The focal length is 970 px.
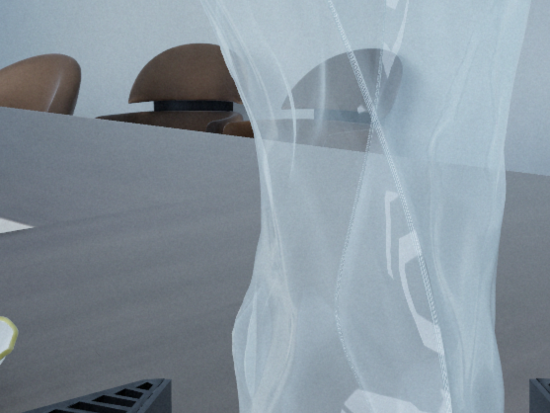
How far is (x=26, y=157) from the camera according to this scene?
126.9 centimetres

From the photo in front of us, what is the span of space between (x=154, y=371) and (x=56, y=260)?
0.256 meters

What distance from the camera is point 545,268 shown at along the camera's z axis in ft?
2.289

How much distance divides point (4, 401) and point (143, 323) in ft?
0.415

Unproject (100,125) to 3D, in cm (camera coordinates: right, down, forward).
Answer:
(-29.0, -13.4, 163.5)

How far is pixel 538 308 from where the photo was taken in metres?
0.600

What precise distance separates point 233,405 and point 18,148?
972mm

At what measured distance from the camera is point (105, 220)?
0.875m

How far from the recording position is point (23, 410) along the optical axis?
456mm

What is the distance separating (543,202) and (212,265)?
1.297ft

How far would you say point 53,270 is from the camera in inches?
27.78

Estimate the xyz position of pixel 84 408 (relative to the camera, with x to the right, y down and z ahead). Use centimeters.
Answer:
(-2.8, 3.0, 14.7)

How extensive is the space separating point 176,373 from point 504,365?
0.170 m

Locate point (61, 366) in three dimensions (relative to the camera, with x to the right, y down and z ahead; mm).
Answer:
(-110, 83, 513)

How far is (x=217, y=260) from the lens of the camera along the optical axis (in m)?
0.730

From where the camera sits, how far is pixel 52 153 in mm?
1305

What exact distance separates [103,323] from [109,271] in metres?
0.123

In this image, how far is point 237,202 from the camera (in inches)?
37.79
